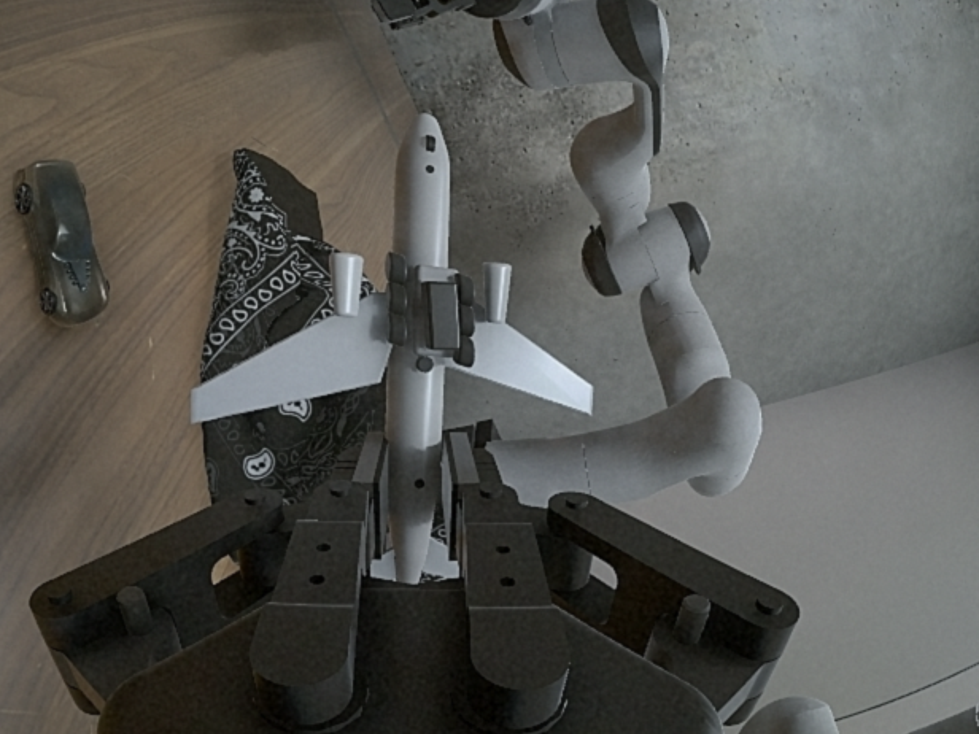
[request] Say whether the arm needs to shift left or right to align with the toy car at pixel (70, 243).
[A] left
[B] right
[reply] [A]
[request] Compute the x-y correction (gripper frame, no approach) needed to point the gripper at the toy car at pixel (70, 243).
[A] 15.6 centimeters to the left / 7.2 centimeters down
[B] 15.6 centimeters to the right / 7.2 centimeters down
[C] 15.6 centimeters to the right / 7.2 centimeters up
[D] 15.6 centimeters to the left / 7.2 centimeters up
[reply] [D]
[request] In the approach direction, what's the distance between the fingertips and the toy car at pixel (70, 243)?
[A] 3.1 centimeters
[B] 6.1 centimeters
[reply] [B]
